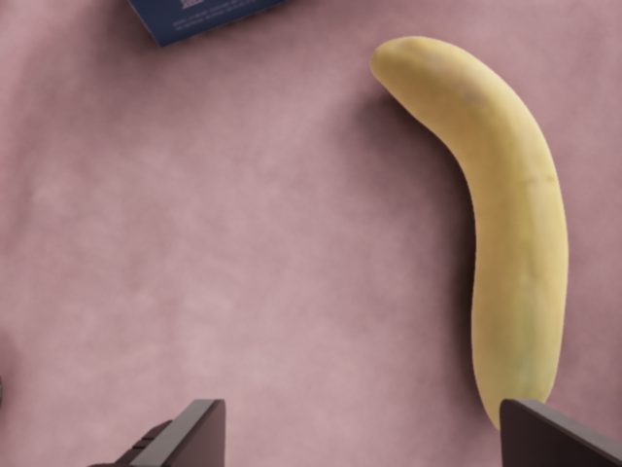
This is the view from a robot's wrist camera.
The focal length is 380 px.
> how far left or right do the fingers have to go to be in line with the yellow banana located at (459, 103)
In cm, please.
5 cm to the right
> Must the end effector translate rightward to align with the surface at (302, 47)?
no
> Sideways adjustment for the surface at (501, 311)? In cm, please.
7 cm to the right
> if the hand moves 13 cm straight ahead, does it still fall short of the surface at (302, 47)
no
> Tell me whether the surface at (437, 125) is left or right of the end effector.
right
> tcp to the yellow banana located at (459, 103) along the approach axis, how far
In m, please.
0.06 m
